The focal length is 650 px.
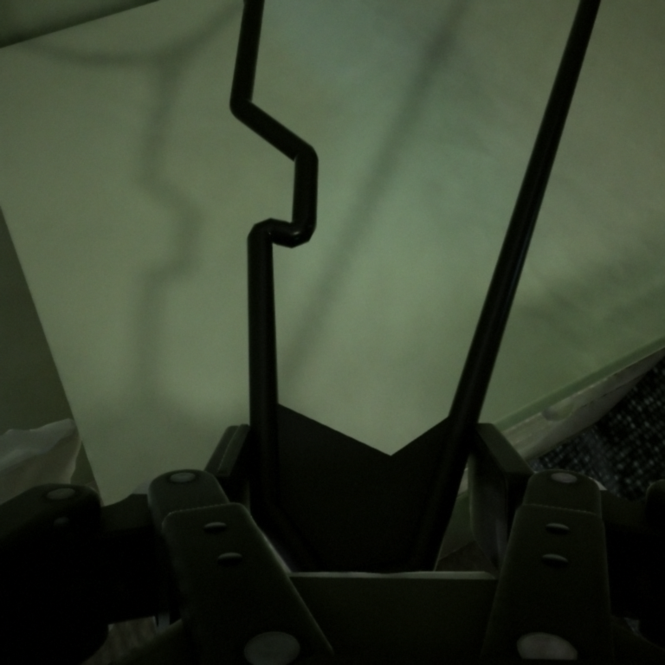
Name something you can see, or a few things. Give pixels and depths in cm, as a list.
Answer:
- black clothes hanger (322,497): 14.6 cm

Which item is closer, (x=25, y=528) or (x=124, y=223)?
(x=25, y=528)

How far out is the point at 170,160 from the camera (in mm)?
309

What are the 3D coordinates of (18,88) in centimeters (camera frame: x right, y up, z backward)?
(-16.1, 12.5, -33.3)

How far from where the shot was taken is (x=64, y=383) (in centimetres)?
25.2

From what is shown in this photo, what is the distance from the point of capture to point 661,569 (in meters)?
0.105

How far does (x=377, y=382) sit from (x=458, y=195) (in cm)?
10.3

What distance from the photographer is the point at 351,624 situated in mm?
74

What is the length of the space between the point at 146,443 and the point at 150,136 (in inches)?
6.22

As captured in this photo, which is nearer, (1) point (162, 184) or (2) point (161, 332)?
(2) point (161, 332)

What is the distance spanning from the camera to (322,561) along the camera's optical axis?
138 millimetres

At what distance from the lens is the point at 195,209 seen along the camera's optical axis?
0.966 ft

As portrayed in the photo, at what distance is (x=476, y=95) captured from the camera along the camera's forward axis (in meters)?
0.331

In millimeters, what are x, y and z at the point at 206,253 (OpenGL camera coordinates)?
(-55, 34, -282)

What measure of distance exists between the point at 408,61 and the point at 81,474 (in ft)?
2.200

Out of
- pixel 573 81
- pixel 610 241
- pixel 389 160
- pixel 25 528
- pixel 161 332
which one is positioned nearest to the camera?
pixel 25 528

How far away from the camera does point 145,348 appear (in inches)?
10.21

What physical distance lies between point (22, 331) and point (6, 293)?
2.11 inches
